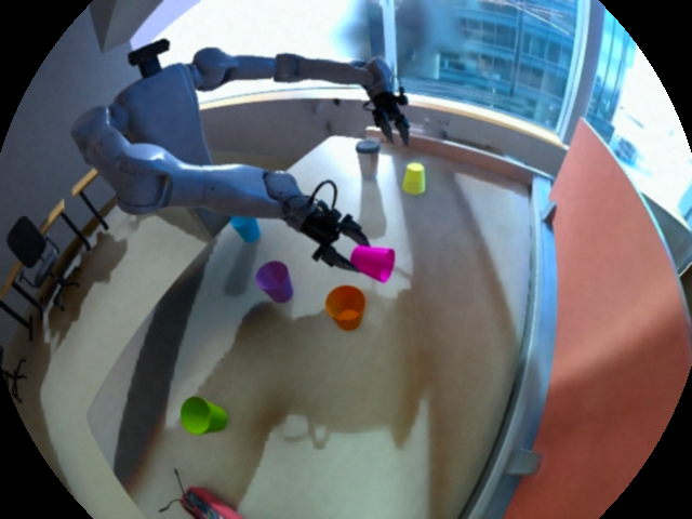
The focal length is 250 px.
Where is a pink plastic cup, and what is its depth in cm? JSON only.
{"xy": [374, 258], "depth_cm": 51.3}
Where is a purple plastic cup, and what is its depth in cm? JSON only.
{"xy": [275, 276], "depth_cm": 57.9}
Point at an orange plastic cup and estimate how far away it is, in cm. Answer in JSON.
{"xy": [338, 301], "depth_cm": 51.8}
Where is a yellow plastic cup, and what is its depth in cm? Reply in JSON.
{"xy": [415, 177], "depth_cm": 73.1}
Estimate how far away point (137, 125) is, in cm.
39.8
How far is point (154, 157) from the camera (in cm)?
30.3
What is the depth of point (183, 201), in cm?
37.3
